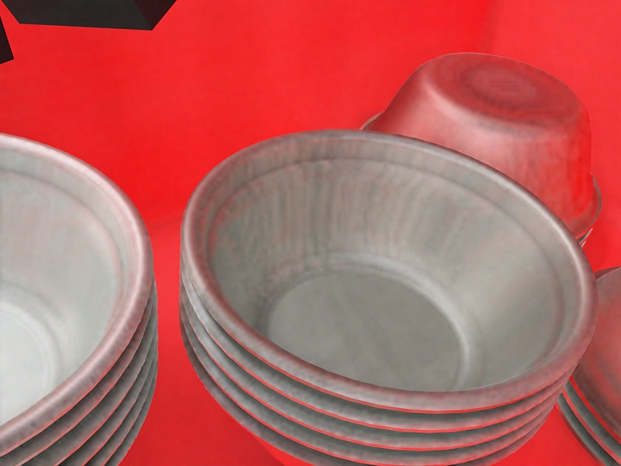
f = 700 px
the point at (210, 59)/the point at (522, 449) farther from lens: the point at (210, 59)
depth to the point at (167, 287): 342 mm
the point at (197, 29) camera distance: 342 mm
